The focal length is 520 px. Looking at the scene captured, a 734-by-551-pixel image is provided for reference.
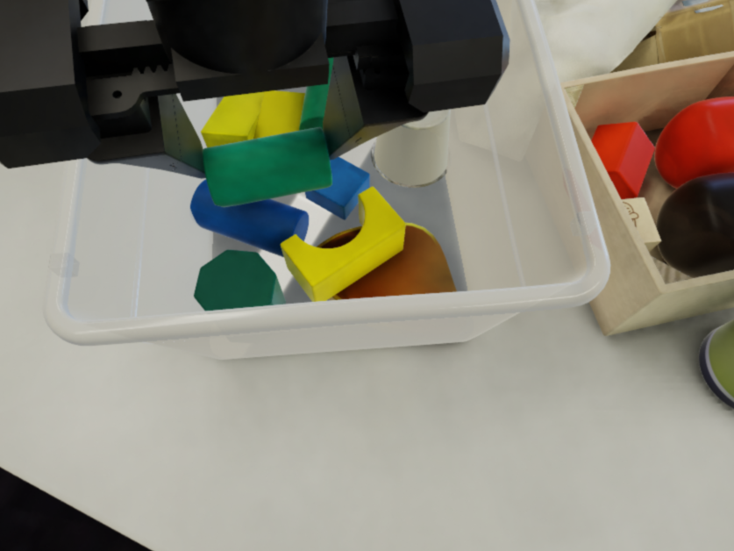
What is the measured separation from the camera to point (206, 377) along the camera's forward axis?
0.282 m

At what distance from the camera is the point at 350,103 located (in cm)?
21.7

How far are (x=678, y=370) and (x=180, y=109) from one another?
0.287 meters

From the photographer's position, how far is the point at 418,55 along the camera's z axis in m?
0.181

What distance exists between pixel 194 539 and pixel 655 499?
22.7cm

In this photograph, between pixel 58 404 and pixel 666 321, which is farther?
pixel 666 321

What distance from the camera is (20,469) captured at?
0.262 m

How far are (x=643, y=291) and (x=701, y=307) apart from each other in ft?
0.189

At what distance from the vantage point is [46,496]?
0.942 m

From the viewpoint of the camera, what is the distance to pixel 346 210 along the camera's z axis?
1.023 ft

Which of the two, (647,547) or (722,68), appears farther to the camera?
(722,68)

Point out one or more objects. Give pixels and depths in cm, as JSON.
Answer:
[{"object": "yellow block", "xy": [310, 271], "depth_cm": 26.1}, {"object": "green block", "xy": [296, 153], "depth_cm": 25.4}]

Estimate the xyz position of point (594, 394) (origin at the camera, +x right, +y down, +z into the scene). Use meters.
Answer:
(0.122, 0.064, 0.282)

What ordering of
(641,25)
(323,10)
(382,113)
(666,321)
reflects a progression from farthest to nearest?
(641,25) > (666,321) > (382,113) > (323,10)

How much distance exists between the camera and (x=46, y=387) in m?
0.279

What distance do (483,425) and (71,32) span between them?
0.246 m

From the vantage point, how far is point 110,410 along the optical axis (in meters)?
0.274

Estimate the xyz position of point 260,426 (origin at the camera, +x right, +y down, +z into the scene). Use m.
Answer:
(-0.056, 0.079, 0.272)
